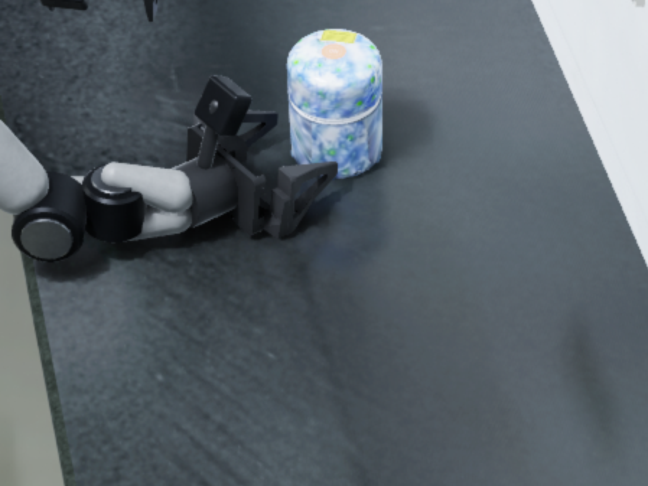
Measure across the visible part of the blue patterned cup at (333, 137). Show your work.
Real size ≈ 8.5 cm
Edge pixels: (291, 140), (382, 135)
Size in the image = √((382 − 291)² + (140 − 135)²) = 91 px
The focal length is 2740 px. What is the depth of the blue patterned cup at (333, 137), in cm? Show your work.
Depth = focal length × real size / size in the image = 2740 × 8.5 / 91 = 255.9 cm
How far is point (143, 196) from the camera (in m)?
2.461
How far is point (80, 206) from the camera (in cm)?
244.5
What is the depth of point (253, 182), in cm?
247.2
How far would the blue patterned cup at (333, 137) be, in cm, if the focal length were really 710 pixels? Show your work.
Depth = focal length × real size / size in the image = 710 × 8.5 / 91 = 66.3 cm
